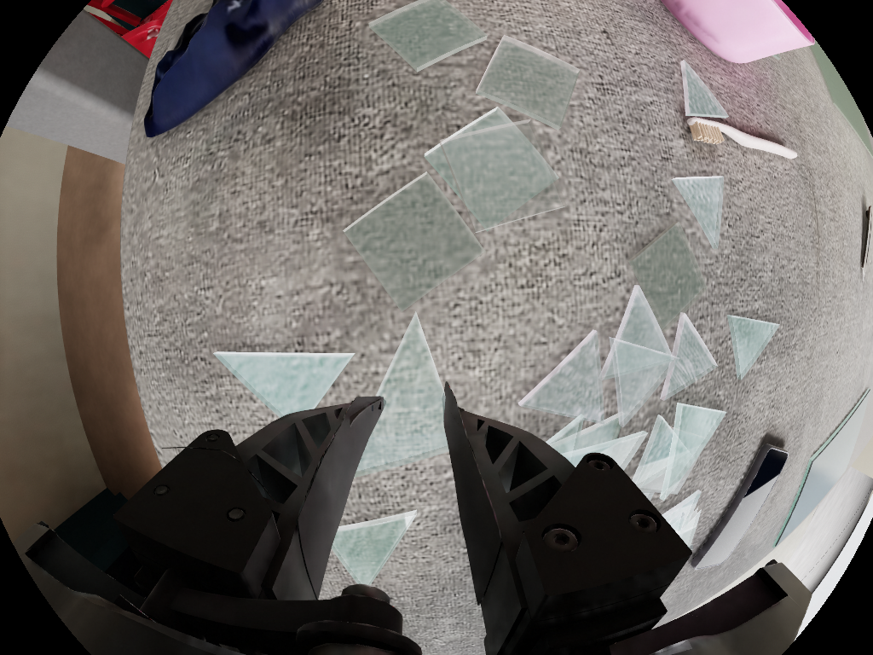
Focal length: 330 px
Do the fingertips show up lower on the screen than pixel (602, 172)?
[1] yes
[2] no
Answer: [1] yes
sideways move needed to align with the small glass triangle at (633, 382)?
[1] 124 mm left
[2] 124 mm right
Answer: [2] 124 mm right
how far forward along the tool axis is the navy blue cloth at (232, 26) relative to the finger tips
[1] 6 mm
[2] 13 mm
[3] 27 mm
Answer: [3] 27 mm
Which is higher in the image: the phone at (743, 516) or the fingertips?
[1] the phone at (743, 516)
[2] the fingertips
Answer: [2] the fingertips
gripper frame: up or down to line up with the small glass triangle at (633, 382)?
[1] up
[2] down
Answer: [2] down
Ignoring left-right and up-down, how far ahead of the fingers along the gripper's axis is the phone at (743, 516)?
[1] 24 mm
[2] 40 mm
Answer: [1] 24 mm
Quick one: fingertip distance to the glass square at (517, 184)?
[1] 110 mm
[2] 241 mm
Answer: [1] 110 mm
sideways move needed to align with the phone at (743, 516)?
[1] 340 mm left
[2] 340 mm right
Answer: [2] 340 mm right
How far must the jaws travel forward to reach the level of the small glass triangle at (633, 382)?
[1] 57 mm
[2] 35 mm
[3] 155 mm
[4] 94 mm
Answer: [2] 35 mm
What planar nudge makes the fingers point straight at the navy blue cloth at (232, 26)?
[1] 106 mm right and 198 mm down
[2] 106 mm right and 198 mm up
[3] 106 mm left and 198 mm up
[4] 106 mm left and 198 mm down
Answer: [3] 106 mm left and 198 mm up
